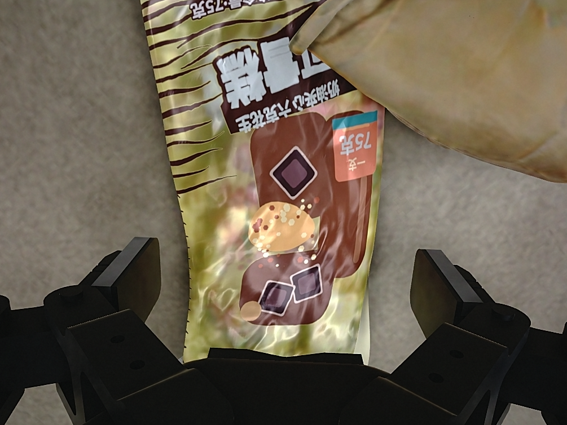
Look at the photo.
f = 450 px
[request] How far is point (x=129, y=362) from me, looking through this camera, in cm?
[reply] 7.5cm
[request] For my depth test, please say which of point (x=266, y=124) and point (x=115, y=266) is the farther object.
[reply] point (x=266, y=124)
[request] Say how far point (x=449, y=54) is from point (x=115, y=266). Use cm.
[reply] 10.1cm
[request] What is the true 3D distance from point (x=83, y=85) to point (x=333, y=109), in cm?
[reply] 9.0cm
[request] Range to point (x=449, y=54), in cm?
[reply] 10.4cm
